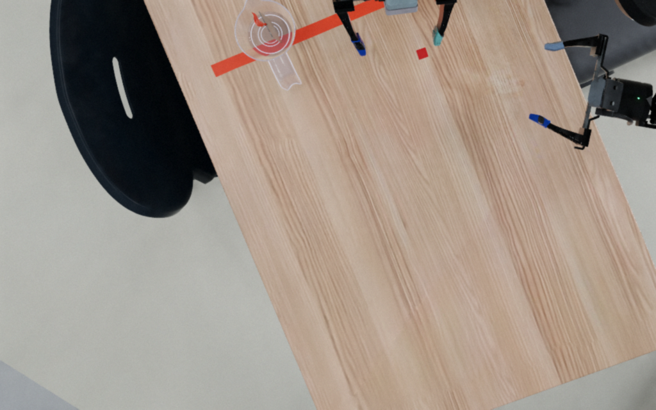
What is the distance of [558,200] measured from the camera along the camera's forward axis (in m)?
2.224

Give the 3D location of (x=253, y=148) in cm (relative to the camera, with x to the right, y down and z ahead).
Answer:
(-11.8, -9.0, 224.8)

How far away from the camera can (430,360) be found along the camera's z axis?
2250 mm

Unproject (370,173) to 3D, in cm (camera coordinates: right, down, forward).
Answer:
(6.7, -4.9, 223.9)

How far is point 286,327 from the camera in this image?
7.416 ft

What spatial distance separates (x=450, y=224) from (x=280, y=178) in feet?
0.909

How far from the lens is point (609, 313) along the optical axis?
2.230 metres

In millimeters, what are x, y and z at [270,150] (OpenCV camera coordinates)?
(-92, -86, 2246)

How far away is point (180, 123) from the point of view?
8.055ft

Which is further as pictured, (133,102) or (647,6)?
(133,102)

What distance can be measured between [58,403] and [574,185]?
1.301 m

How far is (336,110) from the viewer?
2.237 meters

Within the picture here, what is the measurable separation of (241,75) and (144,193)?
0.791 ft

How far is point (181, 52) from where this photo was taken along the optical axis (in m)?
2.246

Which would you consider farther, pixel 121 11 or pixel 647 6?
pixel 121 11

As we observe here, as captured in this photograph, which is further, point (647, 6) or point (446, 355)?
point (446, 355)

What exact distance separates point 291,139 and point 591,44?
0.504 metres

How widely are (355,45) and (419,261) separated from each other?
40.9 cm

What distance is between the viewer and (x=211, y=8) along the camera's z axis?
2239mm

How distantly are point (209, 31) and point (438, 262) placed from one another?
516mm

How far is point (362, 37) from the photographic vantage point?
7.310 ft
